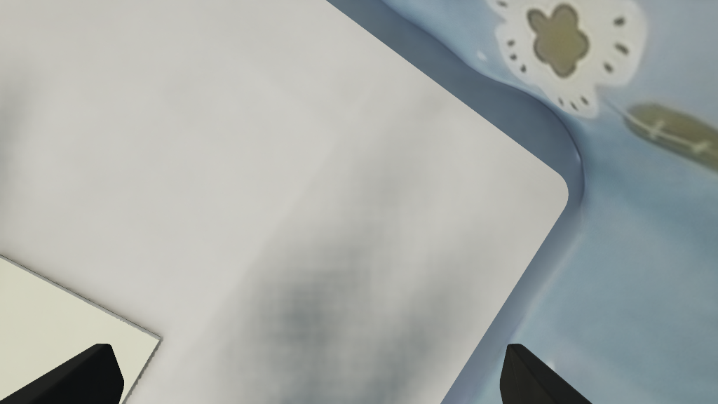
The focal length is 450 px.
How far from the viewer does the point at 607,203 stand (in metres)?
0.309

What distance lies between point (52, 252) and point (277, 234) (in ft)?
0.457

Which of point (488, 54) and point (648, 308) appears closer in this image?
point (648, 308)

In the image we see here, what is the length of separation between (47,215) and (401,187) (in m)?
0.227

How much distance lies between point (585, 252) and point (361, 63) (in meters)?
0.199

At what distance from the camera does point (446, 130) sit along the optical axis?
31.6 centimetres

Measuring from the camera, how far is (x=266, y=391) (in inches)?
11.88

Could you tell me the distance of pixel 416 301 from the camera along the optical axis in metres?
0.315

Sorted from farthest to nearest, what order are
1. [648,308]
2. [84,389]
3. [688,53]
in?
[648,308] > [688,53] > [84,389]

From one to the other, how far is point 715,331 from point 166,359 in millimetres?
300

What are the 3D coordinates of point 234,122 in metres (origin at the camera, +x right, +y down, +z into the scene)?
(-0.082, -0.052, 0.297)

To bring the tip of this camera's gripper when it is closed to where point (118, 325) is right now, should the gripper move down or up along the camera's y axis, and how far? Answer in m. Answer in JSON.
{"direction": "down", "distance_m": 0.040}

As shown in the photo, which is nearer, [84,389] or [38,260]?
[84,389]

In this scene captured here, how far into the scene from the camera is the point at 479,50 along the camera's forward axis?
30.1 centimetres

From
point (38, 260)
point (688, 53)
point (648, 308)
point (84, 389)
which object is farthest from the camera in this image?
point (38, 260)

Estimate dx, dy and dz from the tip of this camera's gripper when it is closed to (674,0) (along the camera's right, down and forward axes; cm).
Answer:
(14.0, -11.9, 8.0)

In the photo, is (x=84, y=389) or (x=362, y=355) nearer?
(x=84, y=389)

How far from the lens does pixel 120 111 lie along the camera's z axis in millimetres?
288

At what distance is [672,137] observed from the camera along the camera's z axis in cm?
22.5

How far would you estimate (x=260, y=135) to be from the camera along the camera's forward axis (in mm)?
299

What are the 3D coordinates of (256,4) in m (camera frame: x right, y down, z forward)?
(-0.068, -0.130, 0.298)

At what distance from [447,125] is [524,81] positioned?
0.186 ft

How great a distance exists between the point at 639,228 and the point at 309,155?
210 mm

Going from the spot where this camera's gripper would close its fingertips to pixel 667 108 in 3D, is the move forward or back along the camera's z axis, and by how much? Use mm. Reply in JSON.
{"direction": "forward", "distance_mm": 107}

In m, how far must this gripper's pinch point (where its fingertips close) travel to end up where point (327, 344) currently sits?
0.211

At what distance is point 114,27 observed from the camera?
0.287 meters

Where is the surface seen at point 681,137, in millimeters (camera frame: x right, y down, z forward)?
(158, -31, 221)
